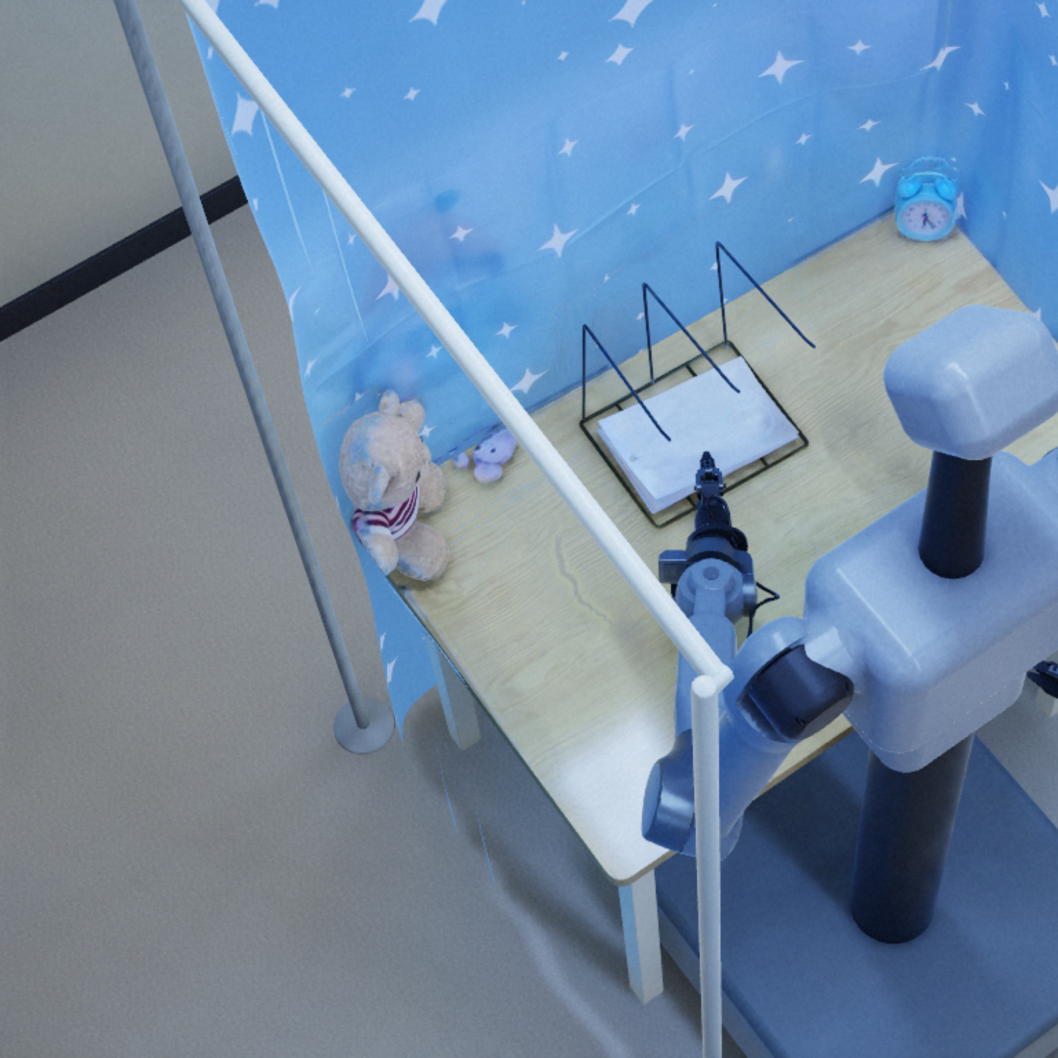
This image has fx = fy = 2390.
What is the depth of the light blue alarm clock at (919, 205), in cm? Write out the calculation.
Real span ≈ 9.2 cm
Opposite edges: (894, 203), (955, 209)
Span in pixels = √((955 - 894)² + (209 - 203)²) = 61 px
Distance from the camera = focal length · real span / span in pixels = 2390 · 9.2 / 61 = 360.5 cm
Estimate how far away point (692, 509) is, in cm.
337.7
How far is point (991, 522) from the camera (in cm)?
265.2
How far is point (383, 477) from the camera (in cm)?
309.0
